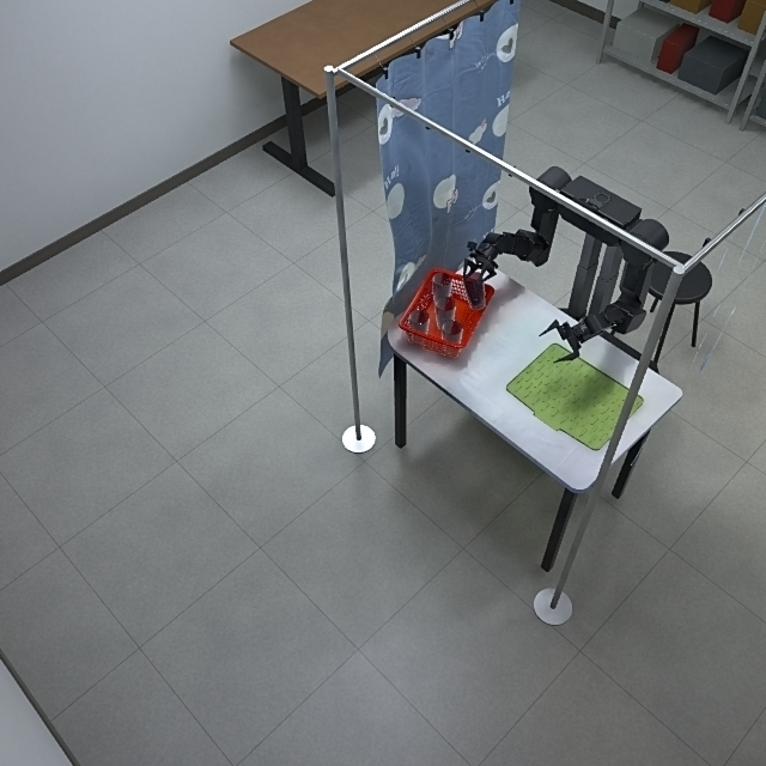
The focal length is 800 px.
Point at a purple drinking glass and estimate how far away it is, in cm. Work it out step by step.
Pixel: (474, 291)
Edge pixels: (470, 272), (479, 309)
Size in pixels = sqrt((479 - 470)**2 + (309 - 272)**2) = 38 px
Actual size ~ 13.8 cm
Depth = focal length * actual size / size in pixels = 800 * 13.8 / 38 = 290.5 cm
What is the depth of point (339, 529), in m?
3.410
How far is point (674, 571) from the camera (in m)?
3.263
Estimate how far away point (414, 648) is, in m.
3.095
